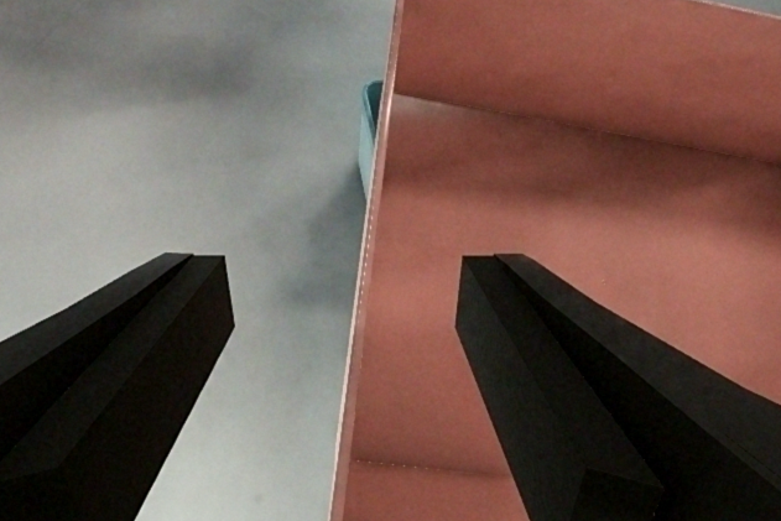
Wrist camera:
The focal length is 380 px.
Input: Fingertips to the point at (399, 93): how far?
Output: 0.195 m
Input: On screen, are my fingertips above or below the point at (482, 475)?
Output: above
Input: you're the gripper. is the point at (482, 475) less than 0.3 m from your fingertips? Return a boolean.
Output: true
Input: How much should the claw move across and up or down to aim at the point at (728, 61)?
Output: 0.201 m right, 0.046 m up
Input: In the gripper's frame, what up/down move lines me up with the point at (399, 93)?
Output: 0.026 m up
